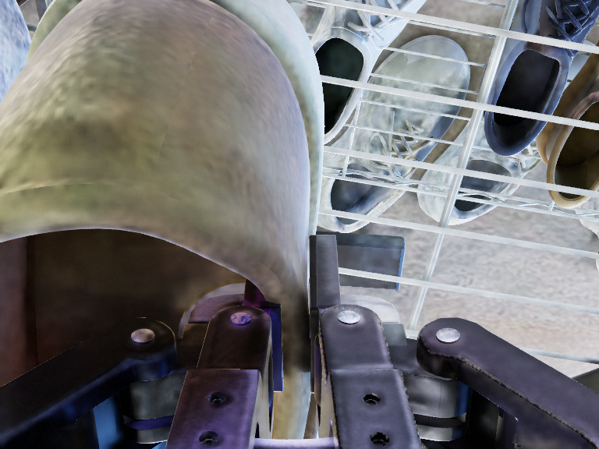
For the fingertips to be even with the wire shoe rack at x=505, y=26, the arm must advance 4.5 inches.
The TCP must translate sideways to align with the wire shoe rack, by 3.1 inches to the right.
